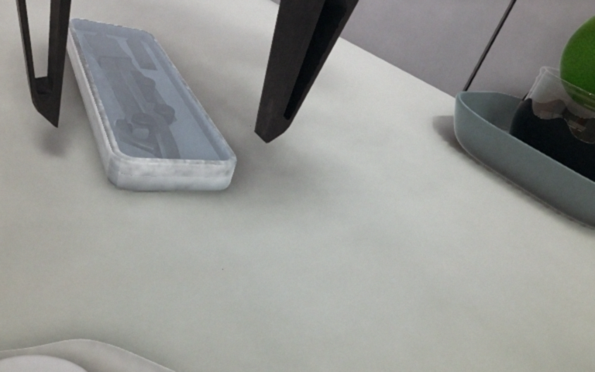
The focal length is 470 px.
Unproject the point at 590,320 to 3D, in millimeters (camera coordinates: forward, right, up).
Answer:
(167, 105, -48)

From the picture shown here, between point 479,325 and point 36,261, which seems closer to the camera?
point 36,261

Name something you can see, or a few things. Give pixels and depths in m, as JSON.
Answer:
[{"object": "grey blue dish", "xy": [490, 141], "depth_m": 0.258}]

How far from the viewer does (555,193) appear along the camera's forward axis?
0.241 metres

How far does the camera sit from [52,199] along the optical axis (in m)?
0.128

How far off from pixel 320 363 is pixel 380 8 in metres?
0.378

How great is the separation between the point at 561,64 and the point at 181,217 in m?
0.239

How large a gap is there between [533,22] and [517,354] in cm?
29.5

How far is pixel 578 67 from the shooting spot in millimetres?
256

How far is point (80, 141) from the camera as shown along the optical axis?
0.156m

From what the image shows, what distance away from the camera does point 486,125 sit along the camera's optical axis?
25.6 cm

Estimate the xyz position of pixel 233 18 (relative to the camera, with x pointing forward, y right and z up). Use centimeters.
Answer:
(37.1, -5.1, 13.2)

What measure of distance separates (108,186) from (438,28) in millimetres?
336

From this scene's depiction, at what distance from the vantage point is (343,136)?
23.8 centimetres

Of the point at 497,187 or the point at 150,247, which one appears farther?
the point at 497,187

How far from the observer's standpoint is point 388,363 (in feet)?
0.386

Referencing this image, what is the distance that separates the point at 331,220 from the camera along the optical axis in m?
0.166

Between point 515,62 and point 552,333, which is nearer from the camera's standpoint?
point 552,333
